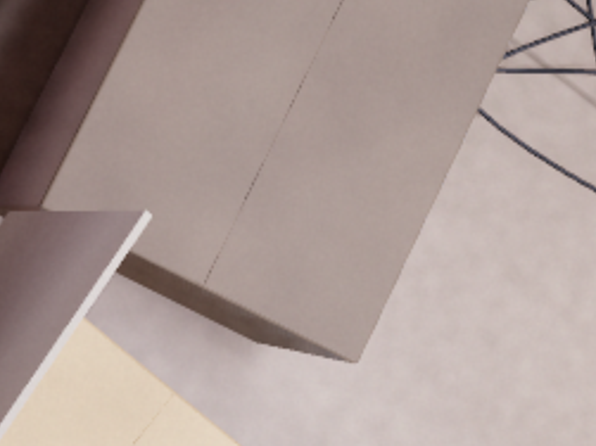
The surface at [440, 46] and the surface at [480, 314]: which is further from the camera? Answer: The surface at [480, 314]
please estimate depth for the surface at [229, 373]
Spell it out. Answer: Nine feet
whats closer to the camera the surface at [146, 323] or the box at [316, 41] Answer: The box at [316, 41]
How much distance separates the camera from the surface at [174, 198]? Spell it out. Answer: Eight feet
